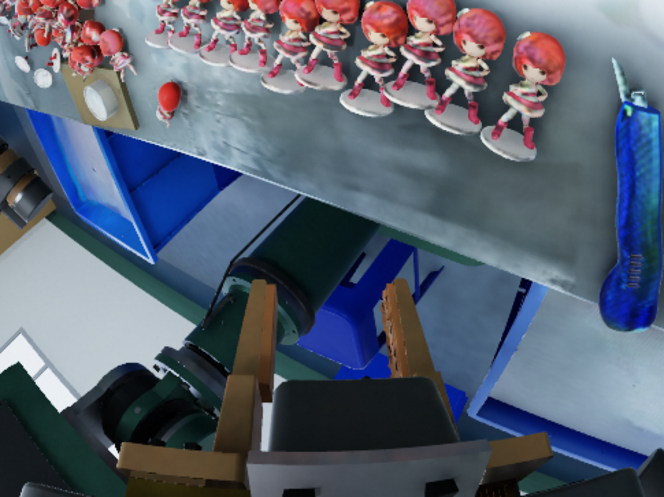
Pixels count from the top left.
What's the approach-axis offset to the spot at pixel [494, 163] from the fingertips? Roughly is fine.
7 centimetres
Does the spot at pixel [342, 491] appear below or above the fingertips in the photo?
Below
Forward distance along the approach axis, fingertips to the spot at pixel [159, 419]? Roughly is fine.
10 centimetres
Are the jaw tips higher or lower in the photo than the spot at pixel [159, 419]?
Higher
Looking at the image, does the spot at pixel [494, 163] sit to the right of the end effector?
Yes
